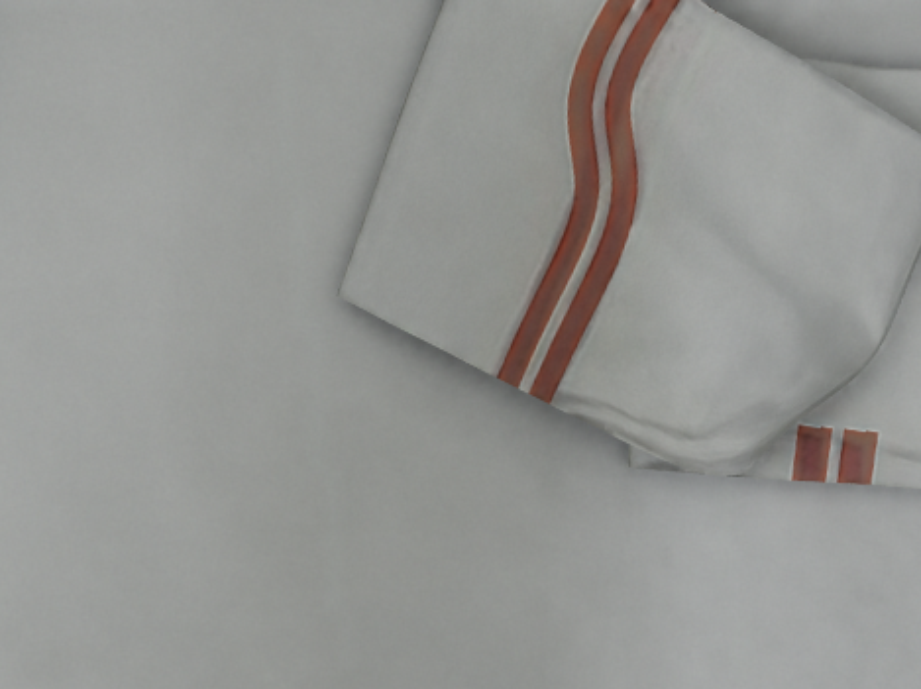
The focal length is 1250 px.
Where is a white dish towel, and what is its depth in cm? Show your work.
Pixel: (747, 218)
Edges: (678, 470), (771, 41)
Apparent span = √((771 - 678)² + (470 - 41)²) = 439 px
Real span ≈ 14.6 cm
Distance = focal length · real span / apparent span = 1250 · 14.6 / 439 = 41.6 cm
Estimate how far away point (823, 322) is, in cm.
41.6
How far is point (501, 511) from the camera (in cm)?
46.7
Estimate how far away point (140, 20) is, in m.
0.447
